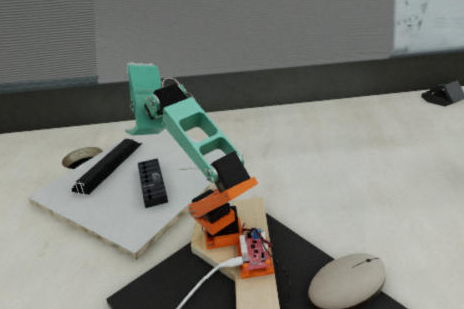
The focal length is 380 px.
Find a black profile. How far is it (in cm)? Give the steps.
Location: (121, 155)
Opposite edges: (77, 193), (133, 140)
Span in the image = √((133 - 77)² + (193 - 140)²) = 77 px
Physical span ≈ 15.0 cm
Depth = focal length · physical span / span in the image = 380 · 15.0 / 77 = 74.0 cm
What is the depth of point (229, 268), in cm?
50.6
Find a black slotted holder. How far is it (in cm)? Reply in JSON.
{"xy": [158, 196], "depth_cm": 62.9}
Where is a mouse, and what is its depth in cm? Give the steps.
Location: (355, 278)
Opposite edges: (309, 303), (384, 265)
Span in the image = √((384 - 309)² + (303 - 265)²) = 84 px
Physical span ≈ 11.1 cm
Depth = focal length · physical span / span in the image = 380 · 11.1 / 84 = 50.2 cm
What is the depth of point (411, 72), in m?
1.007
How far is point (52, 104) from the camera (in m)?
0.884
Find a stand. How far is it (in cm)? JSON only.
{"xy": [441, 96], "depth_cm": 97.1}
